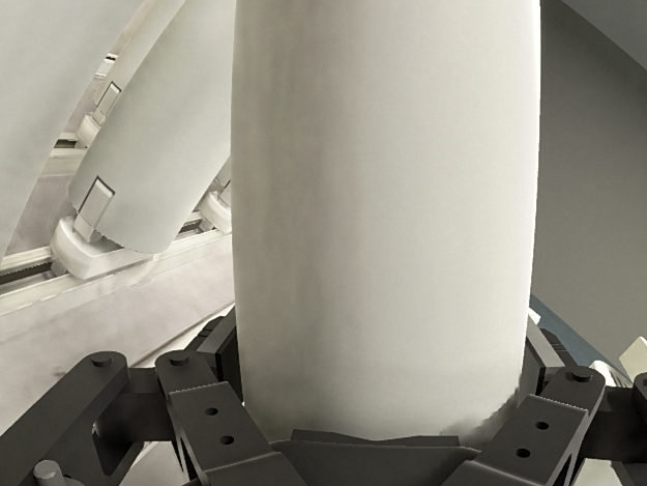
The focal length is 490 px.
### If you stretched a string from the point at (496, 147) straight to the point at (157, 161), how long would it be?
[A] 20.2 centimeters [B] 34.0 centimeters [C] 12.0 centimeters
A

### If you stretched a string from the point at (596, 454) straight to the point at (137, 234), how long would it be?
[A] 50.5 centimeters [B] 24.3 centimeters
B

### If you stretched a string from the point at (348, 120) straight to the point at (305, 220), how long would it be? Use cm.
2.0 centimeters

